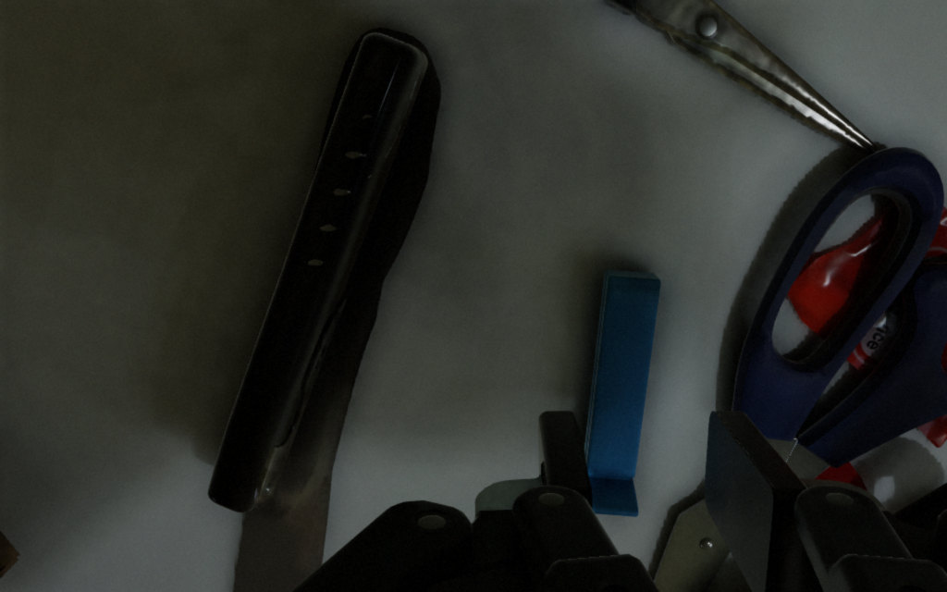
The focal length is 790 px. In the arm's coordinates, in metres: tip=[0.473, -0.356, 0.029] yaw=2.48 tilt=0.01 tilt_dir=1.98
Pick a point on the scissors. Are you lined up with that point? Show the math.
Scissors: at (877, 414)
Going straight down, the gripper lands at: (609, 388)
Offset right in the image ≈ 0.068 m
Offset up in the image ≈ -0.006 m
Image right, in the arm's axes = (cos(yaw), sin(yaw)) = (cos(2.48), sin(2.48)) = (-0.789, 0.614)
Image up, in the arm's axes = (-sin(yaw), cos(yaw)) = (-0.614, -0.789)
Move = offset right × image right + offset up × image up = 0.068 × (-0.789, 0.614) + (-0.006) × (-0.614, -0.789) = (-0.050, 0.046) m
New position = tip + move = (0.473, -0.356) + (-0.050, 0.046) = (0.423, -0.310) m
Distance to move = √((-0.050)² + 0.046²) = 0.068 m
Lined up (within 0.02 m)? 0.068 ≥ 0.02, so no
